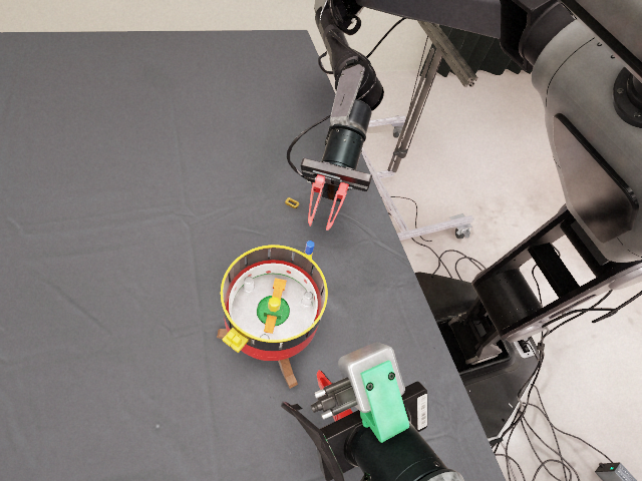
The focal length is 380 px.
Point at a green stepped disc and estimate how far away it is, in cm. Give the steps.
Pixel: (266, 307)
Edges: (256, 311), (288, 311)
Size in the image = 288 - 256 = 32 px
Real size ~ 4.8 cm
Depth = focal length * real size / size in the image = 380 * 4.8 / 32 = 57.0 cm
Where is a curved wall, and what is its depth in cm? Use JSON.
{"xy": [240, 343], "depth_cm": 47.3}
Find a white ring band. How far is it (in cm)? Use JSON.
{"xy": [287, 272], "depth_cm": 59.4}
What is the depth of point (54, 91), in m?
0.933
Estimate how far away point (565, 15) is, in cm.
46.2
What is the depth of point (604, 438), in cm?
159.9
